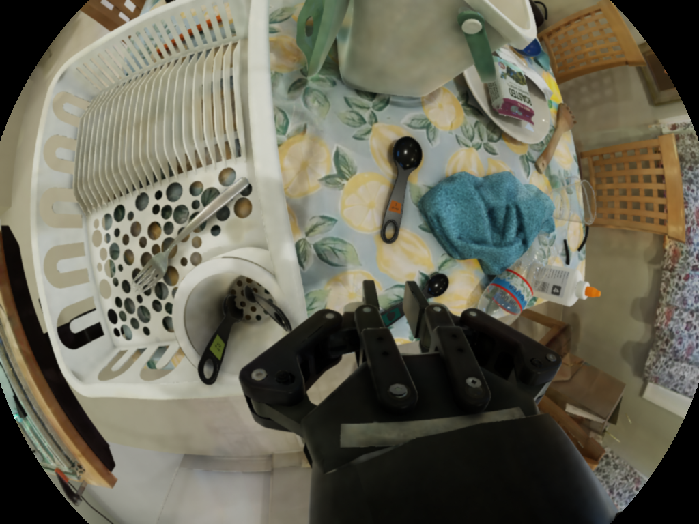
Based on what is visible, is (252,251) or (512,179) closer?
(252,251)

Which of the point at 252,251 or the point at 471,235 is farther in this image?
the point at 471,235

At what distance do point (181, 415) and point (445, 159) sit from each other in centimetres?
157.9

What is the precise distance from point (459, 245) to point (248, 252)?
0.254 meters

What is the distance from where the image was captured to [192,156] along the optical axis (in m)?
0.252

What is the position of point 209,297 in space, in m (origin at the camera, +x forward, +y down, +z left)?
(0.241, 0.038, 0.148)

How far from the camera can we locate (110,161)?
215 millimetres

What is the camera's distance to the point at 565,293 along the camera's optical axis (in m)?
0.287

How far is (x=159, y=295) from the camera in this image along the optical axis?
276 millimetres

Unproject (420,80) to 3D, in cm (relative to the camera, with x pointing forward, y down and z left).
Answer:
(24.6, -22.0, -8.6)

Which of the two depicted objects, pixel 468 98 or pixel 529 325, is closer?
pixel 468 98

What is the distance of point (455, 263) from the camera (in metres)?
0.343

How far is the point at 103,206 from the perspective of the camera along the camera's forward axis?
0.236 m

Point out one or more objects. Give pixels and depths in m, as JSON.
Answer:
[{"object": "medium black measuring spoon", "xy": [216, 348], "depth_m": 0.208}, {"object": "blue cloth", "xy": [501, 224], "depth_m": 0.298}, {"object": "chair", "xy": [615, 222], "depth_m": 0.627}, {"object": "white dish rack", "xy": [105, 144], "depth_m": 0.208}]

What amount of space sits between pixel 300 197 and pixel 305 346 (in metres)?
0.234

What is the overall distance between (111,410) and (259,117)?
6.265 ft

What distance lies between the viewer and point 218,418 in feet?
3.396

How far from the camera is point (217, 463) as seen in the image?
988 mm
